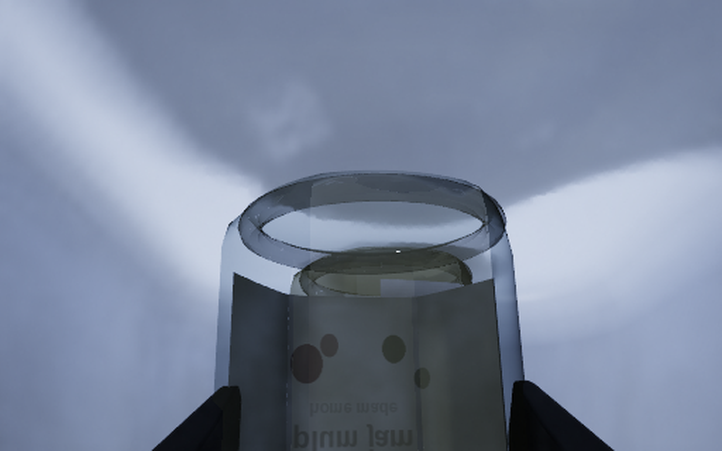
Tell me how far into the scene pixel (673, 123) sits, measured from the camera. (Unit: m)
Roughly 0.107 metres
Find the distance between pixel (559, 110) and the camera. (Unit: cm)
Roughly 10.3 centimetres
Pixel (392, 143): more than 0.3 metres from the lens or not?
No
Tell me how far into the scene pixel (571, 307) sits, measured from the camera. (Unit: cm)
Roughly 19.0 centimetres
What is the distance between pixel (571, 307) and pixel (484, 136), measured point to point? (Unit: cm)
Roughly 9.7 centimetres
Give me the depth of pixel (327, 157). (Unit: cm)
Roughly 11.7 centimetres
